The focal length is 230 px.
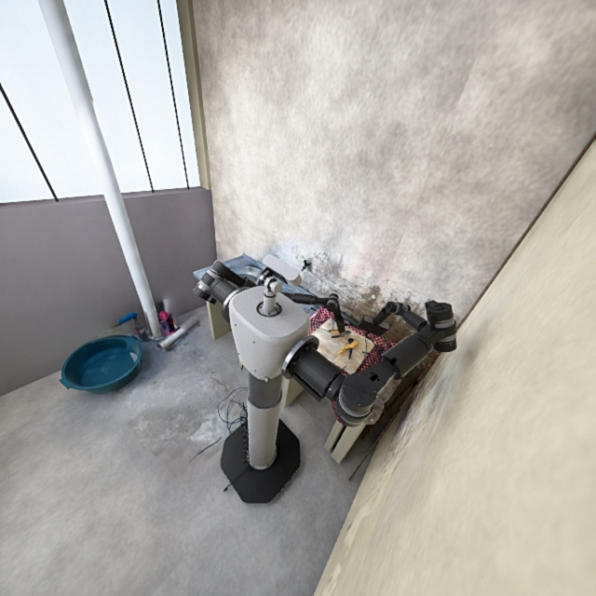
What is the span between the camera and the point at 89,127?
4.363 feet

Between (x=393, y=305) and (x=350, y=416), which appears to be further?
(x=393, y=305)

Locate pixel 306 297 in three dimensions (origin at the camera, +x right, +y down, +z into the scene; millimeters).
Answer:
(50, -3, 1322)

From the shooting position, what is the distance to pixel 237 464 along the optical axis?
1593 millimetres

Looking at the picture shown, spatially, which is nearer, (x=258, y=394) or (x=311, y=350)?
(x=311, y=350)

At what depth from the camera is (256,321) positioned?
77.5 cm

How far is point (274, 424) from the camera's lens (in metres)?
1.258

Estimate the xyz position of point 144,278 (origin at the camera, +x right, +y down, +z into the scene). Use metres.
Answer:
(-1.310, -0.163, 1.981)

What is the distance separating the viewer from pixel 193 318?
2.526 meters

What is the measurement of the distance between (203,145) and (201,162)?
0.148 metres

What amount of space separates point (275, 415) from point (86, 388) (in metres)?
1.567

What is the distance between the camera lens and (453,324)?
76.1cm

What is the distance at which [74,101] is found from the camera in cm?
126.0

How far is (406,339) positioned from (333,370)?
0.248 meters

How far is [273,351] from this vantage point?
0.750m

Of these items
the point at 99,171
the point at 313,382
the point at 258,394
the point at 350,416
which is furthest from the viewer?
the point at 99,171

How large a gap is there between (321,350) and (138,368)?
67.69 inches
